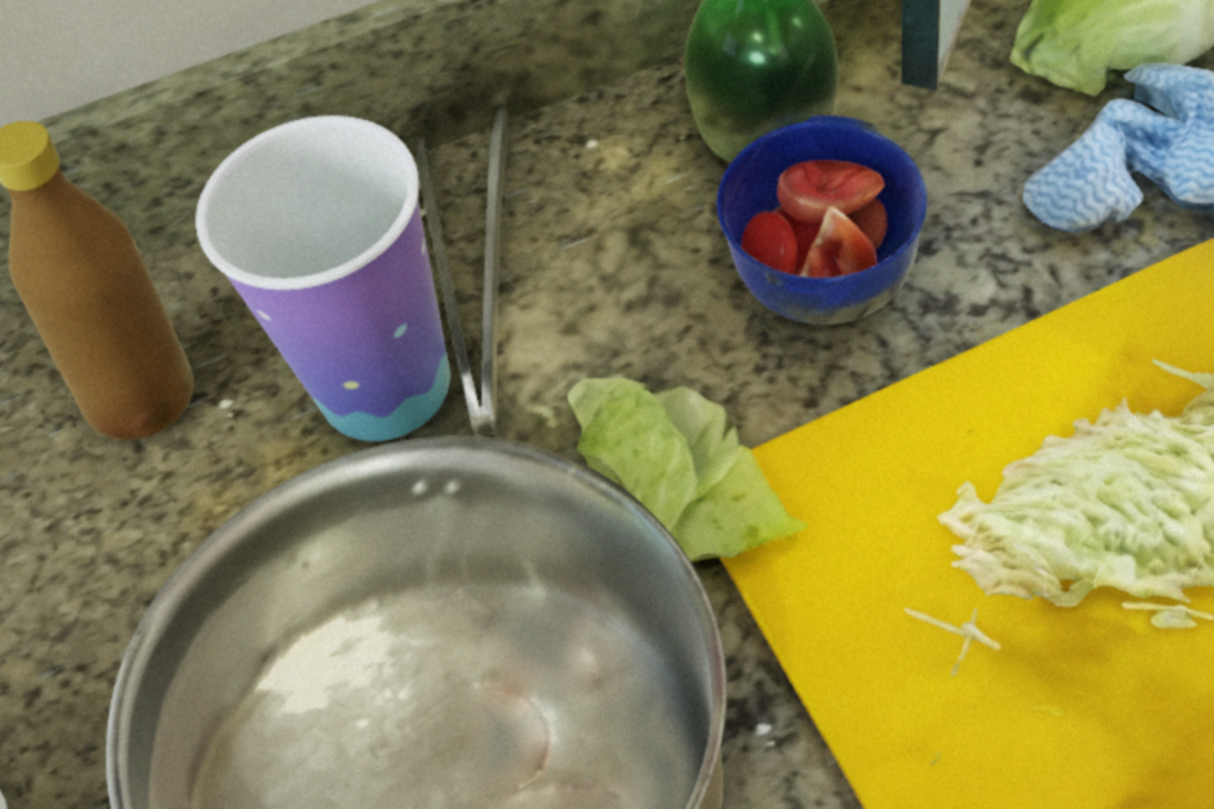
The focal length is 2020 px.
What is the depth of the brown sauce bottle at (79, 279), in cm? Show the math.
Actual size ≈ 5.8 cm
Opposite edges: (26, 306), (138, 250)
Size in the image = √((138 − 26)² + (306 − 250)²) = 125 px
Distance from the camera = focal length × actual size ÷ size in the image = 2020 × 5.8 ÷ 125 = 93.7 cm
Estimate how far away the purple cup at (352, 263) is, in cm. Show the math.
Actual size ≈ 16.8 cm
Opposite edges: (258, 135), (447, 393)
Size in the image = √((447 − 258)² + (393 − 135)²) = 320 px
Distance from the camera = focal length × actual size ÷ size in the image = 2020 × 16.8 ÷ 320 = 106.0 cm
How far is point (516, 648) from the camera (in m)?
0.963
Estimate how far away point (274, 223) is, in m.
1.008
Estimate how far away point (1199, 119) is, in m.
1.131
